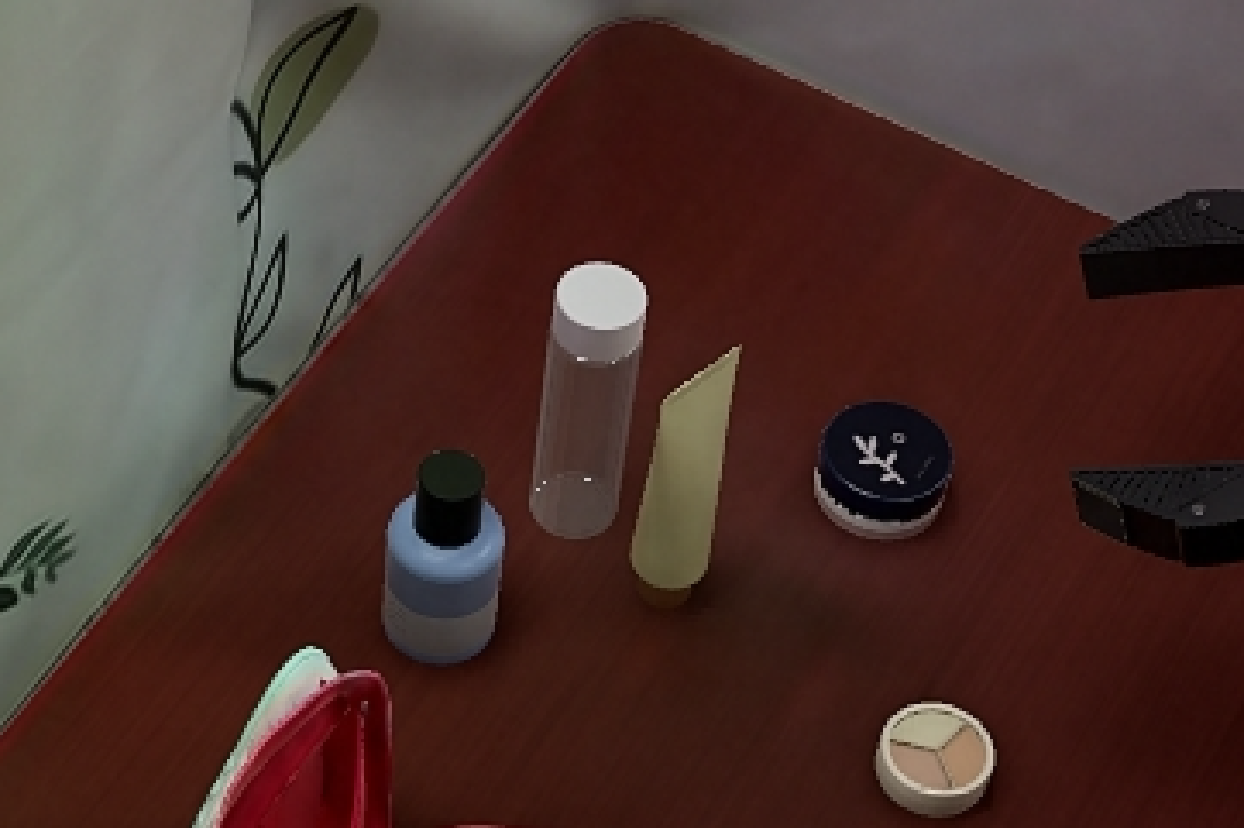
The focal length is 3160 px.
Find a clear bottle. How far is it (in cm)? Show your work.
Pixel: (572, 499)
Endpoints: (536, 426), (628, 440)
Size in the image = √((628 − 536)² + (440 − 426)²) = 93 px
Actual size ≈ 3.7 cm
Depth = focal length × actual size / size in the image = 3160 × 3.7 / 93 = 125.7 cm
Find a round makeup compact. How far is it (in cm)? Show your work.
Pixel: (950, 771)
Endpoints: (877, 761), (993, 761)
Size in the image = 993 − 877 = 116 px
Actual size ≈ 4.6 cm
Depth = focal length × actual size / size in the image = 3160 × 4.6 / 116 = 125.3 cm
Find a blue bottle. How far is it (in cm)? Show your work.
Pixel: (451, 627)
Endpoints: (385, 575), (498, 586)
Size in the image = √((498 − 385)² + (586 − 575)²) = 114 px
Actual size ≈ 4.4 cm
Depth = focal length × actual size / size in the image = 3160 × 4.4 / 114 = 122.0 cm
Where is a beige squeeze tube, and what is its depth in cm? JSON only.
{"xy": [678, 541], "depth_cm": 124.1}
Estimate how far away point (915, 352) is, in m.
1.380
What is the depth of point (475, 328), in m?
1.368
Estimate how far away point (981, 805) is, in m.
1.237
